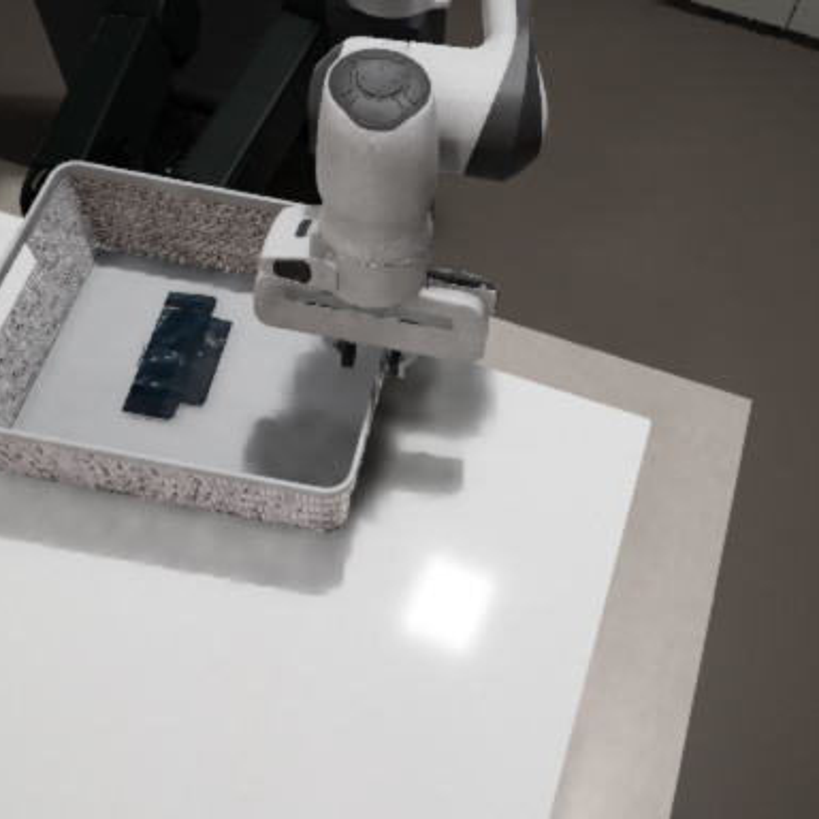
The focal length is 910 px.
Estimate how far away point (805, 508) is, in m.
1.707
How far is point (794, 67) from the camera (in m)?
2.355
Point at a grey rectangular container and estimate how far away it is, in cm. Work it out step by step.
Pixel: (286, 438)
Endpoints: (143, 498), (204, 186)
Size in pixels = √((204 − 143)² + (498 − 186)²) = 318 px
True size ≈ 31.5 cm
Distance from the camera = focal length × true size / size in pixels = 910 × 31.5 / 318 = 90.1 cm
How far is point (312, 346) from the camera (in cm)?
97.4
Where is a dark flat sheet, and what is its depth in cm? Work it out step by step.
Pixel: (178, 350)
Endpoints: (147, 345), (215, 372)
Size in pixels = √((215 − 147)² + (372 − 345)²) = 73 px
True size ≈ 7.9 cm
Distance from the camera = focal length × true size / size in pixels = 910 × 7.9 / 73 = 98.5 cm
